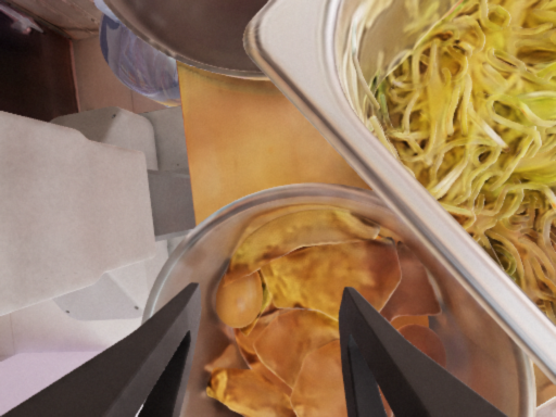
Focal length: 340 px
Q1. What is the depth value of the egg at pixel [230, 299] in m? Answer in a sentence.
A1. In this image, the depth of the egg at pixel [230, 299] is roughly 0.252m.

Q2. What is the depth value of the point at [536, 168] in m? Answer in a sentence.
A2. In this image, the depth of the point at [536, 168] is roughly 0.201m.

Q3. What is the depth value of the point at [437, 394] in m? Answer in a sentence.
A3. In this image, the depth of the point at [437, 394] is roughly 0.060m.

Q4. What is the depth value of the point at [262, 214] in m? Answer in a sentence.
A4. In this image, the depth of the point at [262, 214] is roughly 0.209m.

